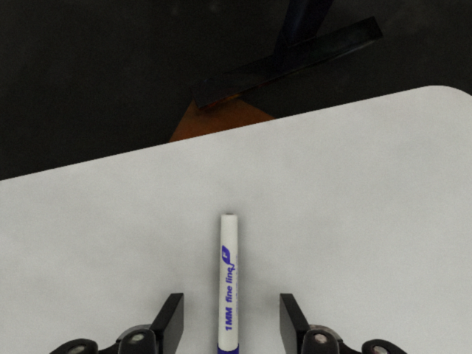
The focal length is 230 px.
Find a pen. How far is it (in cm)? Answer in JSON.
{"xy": [231, 253], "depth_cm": 13.1}
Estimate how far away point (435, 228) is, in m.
0.15
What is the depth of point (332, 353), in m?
0.08
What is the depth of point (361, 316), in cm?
14.1
